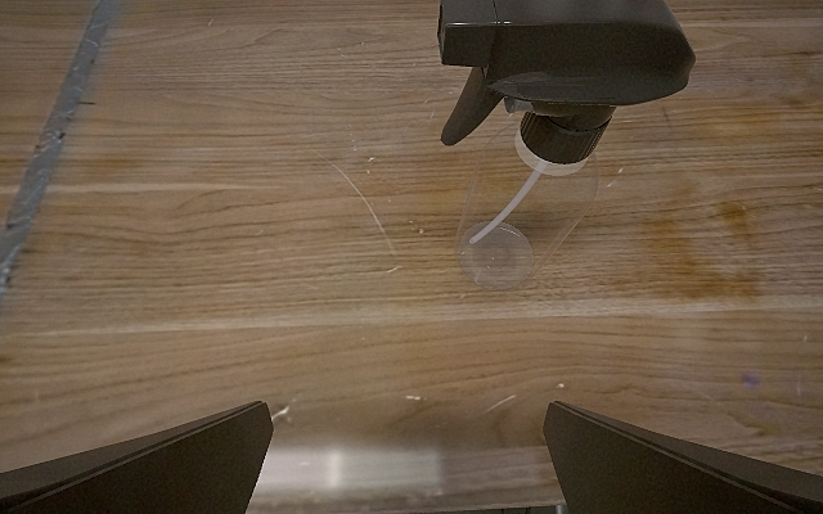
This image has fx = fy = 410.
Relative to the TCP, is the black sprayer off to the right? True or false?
true
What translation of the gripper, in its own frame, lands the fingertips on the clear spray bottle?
right by 52 mm; up by 23 mm; forward by 98 mm
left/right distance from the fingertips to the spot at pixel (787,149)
right by 310 mm
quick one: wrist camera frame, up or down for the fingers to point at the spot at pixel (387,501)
down
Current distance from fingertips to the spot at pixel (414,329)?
approximately 158 mm
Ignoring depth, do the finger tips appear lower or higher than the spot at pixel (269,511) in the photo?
higher
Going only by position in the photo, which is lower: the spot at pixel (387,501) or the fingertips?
the spot at pixel (387,501)
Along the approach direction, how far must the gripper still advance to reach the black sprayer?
approximately 75 mm
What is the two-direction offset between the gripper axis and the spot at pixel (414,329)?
right by 3 mm; down by 87 mm
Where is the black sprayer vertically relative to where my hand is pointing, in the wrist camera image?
up by 67 mm
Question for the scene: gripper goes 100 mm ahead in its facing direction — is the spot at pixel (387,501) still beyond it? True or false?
false
